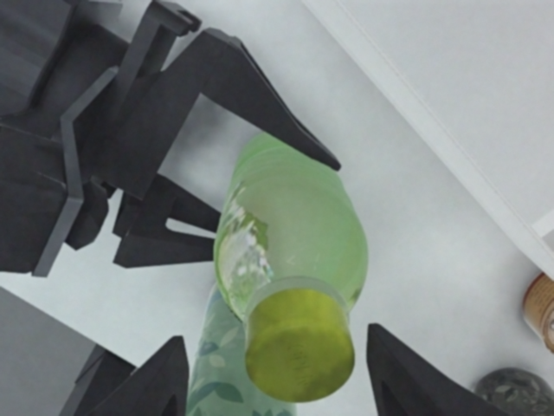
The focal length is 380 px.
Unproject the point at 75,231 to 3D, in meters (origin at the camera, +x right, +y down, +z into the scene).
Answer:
(-0.050, 0.006, 0.094)

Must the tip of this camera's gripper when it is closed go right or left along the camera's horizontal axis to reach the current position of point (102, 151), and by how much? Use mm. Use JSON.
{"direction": "left", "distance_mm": 66}

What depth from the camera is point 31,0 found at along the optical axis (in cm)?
12.4

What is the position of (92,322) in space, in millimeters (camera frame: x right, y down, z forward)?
(-140, 87, 287)

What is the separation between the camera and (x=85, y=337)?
49.78 inches

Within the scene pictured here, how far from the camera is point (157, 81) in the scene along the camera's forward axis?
137 millimetres

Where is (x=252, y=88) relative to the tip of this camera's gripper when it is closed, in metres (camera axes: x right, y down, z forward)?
(-0.009, -0.084, 0.033)

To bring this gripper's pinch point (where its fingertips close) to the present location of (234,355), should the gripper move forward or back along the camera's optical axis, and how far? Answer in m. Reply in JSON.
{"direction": "forward", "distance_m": 0.082}

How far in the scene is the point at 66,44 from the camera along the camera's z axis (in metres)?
0.134

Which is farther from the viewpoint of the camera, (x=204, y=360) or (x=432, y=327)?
(x=432, y=327)

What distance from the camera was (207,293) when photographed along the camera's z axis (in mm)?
278

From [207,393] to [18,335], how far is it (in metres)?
1.401

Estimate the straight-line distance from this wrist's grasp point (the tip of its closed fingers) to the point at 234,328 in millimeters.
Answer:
106

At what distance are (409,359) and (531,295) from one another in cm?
25.0

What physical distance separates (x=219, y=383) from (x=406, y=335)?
0.179m

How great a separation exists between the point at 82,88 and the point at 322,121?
13.3cm

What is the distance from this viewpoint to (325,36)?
209mm

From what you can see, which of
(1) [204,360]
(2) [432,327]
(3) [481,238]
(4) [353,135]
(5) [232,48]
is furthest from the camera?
(2) [432,327]

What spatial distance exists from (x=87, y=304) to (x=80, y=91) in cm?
19.4

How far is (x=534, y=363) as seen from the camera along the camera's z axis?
314 millimetres

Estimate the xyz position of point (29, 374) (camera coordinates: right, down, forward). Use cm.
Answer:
(-86.5, 58.3, 132.8)

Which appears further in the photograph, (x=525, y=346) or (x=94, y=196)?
(x=525, y=346)

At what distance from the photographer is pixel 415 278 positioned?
0.909 feet

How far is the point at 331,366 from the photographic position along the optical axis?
10.1 centimetres

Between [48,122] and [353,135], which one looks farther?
[353,135]

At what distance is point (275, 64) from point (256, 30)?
0.066 ft

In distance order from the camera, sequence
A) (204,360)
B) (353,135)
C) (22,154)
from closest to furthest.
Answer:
(22,154) → (204,360) → (353,135)
